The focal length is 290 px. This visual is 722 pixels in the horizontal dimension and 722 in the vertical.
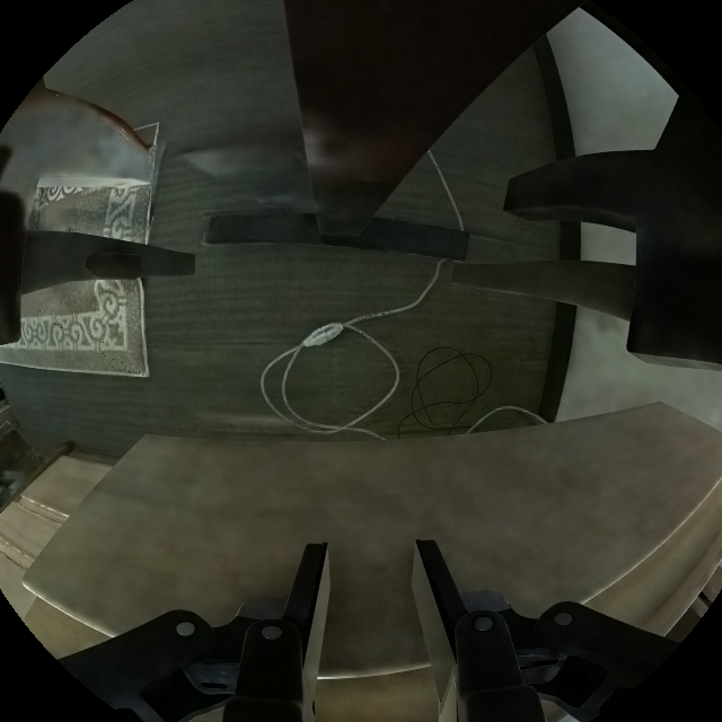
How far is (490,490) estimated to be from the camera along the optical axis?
150 millimetres

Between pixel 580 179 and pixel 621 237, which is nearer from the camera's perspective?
pixel 580 179

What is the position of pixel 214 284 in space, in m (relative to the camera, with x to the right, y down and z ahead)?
(-0.353, -0.184, 0.634)

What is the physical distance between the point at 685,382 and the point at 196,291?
3.711ft

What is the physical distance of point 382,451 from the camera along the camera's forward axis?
195 millimetres

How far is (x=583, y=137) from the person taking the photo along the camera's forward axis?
488 millimetres

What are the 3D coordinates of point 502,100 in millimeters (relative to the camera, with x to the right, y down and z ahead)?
(419, -770, 555)

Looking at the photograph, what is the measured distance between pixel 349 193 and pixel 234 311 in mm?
499

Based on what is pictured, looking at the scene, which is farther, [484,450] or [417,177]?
[417,177]

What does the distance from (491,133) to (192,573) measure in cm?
97.9

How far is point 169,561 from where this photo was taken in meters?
0.09

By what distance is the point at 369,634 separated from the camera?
71mm

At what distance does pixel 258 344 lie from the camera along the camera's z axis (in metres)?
0.69

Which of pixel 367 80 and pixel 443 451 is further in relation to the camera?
pixel 443 451

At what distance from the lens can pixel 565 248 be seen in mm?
684

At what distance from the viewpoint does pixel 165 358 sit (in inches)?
26.20

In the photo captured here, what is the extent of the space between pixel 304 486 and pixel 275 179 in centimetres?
67.6
